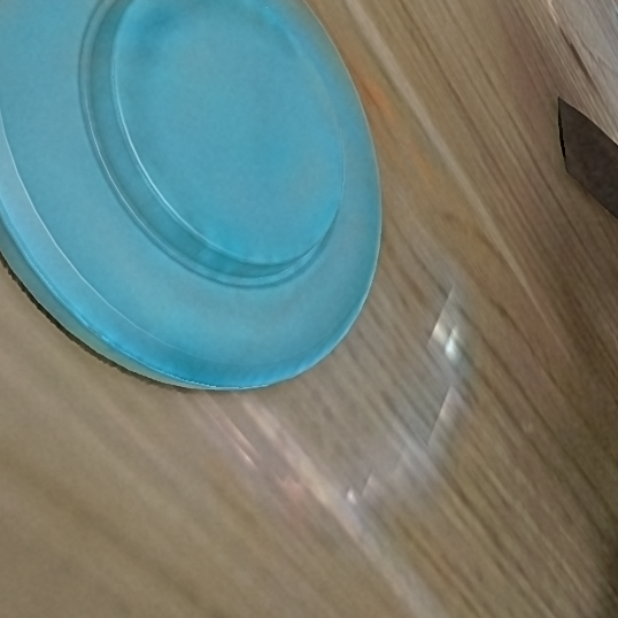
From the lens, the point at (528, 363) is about 24 centimetres away.
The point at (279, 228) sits 15 centimetres from the camera.
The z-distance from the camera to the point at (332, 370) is 18 centimetres.
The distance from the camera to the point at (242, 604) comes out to 15 centimetres.
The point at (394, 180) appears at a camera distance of 21 centimetres.
